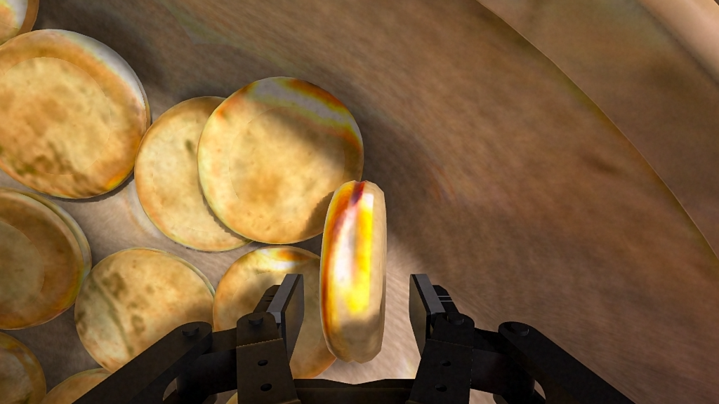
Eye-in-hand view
Which way should the end effector shift to line up with the point at x=107, y=263, left or right? -> left
Which way should the end effector shift to line up with the point at x=295, y=235, left or right? -> left
Which way should the end effector shift to line up with the point at x=198, y=240, left or right? -> left
To get the point at x=295, y=235 straight ahead of the gripper, up or down in its camera view? -> up
